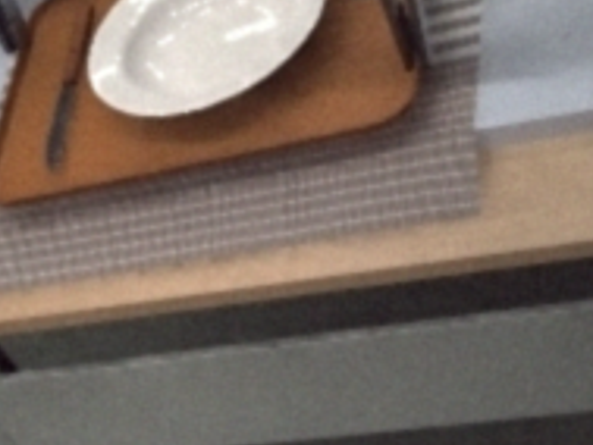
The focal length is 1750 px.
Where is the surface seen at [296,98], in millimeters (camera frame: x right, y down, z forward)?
(0, -96, 1361)

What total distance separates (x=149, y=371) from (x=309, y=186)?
1.324 ft

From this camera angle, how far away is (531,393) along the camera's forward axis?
1.604 metres

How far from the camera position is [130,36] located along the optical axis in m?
1.450

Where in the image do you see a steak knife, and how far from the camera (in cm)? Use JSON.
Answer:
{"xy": [86, 20], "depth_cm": 152.2}

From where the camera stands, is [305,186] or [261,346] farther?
[261,346]

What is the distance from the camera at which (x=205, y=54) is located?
142.6 cm

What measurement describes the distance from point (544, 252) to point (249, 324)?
1.029 meters

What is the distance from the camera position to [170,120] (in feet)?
4.600

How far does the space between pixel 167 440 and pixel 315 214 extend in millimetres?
508

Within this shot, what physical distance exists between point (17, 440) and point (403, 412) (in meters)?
0.413

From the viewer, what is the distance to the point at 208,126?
4.523 feet

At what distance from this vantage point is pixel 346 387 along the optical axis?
163.6cm

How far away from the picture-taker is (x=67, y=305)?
4.469 feet

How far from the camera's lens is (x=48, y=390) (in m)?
1.707

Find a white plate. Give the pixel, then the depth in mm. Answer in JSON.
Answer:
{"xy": [142, 57], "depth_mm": 1447}

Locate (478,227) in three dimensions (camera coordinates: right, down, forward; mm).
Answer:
(130, 4, 1258)
